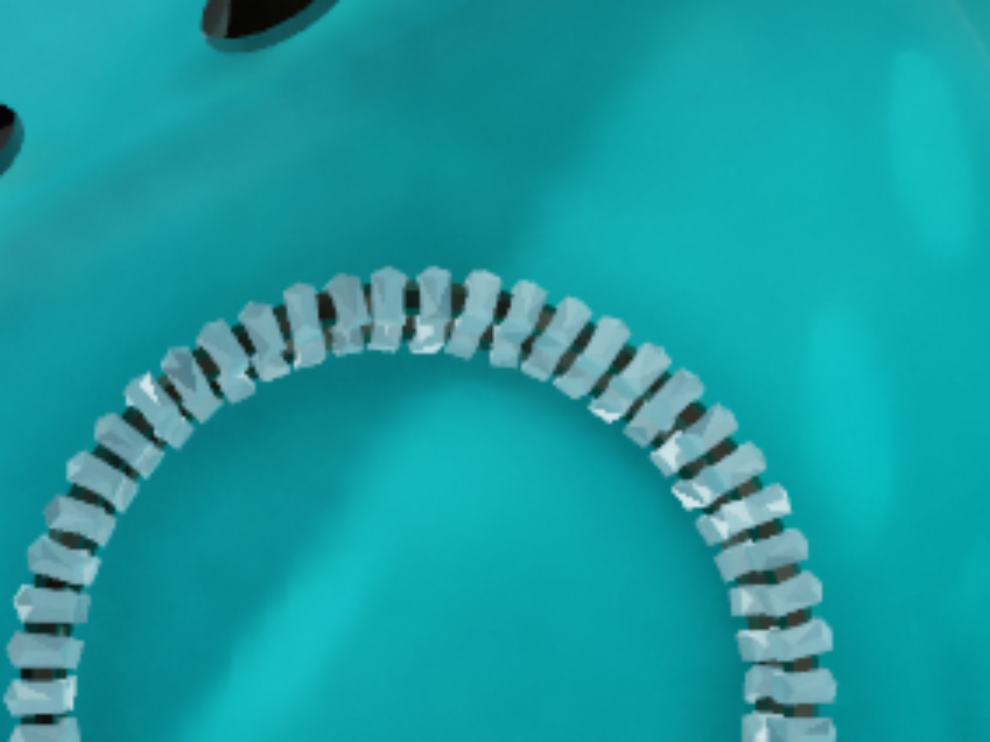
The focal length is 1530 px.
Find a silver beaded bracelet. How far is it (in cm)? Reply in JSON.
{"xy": [785, 603], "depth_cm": 11.9}
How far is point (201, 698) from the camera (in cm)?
12.7
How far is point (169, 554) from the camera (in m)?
0.128
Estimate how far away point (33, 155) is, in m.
0.123
